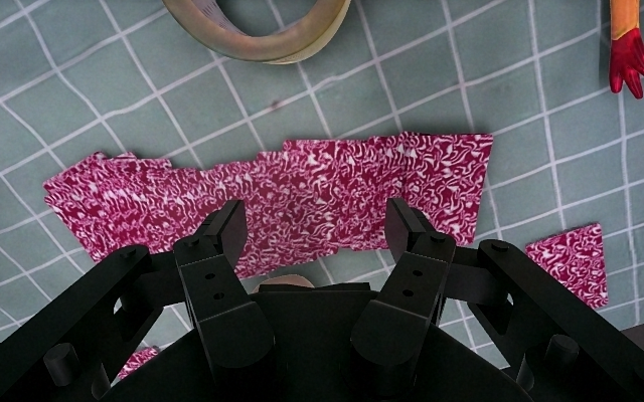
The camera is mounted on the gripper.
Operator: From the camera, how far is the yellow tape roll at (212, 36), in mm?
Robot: 156 millimetres
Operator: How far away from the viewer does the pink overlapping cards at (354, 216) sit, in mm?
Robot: 245 millimetres
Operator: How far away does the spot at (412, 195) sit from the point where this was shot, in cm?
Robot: 23.1 centimetres
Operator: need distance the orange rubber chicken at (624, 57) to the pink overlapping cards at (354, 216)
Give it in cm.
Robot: 18.7 centimetres
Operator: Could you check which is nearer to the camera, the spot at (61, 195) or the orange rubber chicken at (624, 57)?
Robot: the orange rubber chicken at (624, 57)
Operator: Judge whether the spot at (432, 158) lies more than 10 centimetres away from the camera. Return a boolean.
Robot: true
